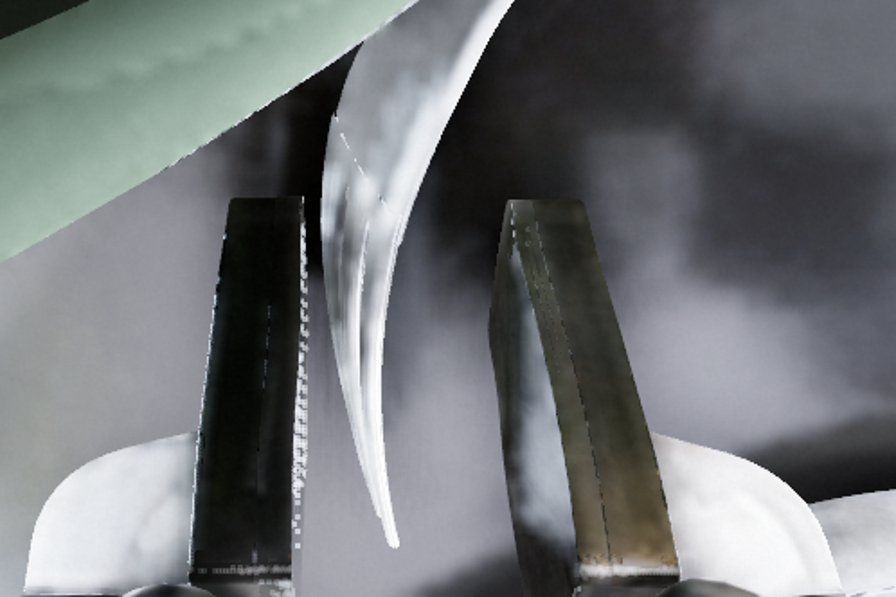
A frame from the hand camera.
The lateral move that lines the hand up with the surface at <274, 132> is 0.013 m left.
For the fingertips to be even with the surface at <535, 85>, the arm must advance 0.011 m.
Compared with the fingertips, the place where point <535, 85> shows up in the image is higher.
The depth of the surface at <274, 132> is 0.107 m.
